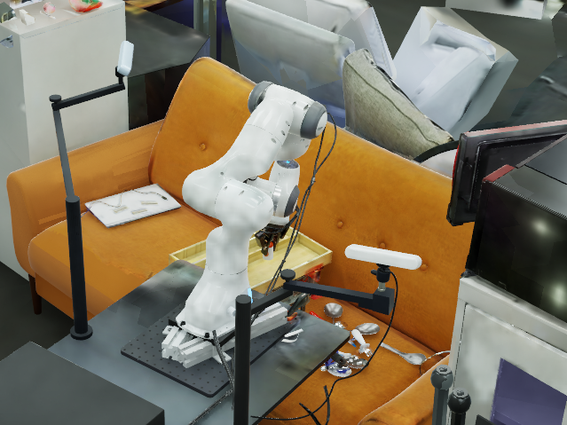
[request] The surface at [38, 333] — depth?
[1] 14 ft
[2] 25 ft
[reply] [1]
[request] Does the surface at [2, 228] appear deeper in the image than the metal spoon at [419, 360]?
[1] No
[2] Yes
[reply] [2]
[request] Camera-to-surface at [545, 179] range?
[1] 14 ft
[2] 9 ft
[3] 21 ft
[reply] [2]
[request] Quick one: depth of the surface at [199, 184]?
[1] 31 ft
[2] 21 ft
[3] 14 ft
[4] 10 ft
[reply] [4]
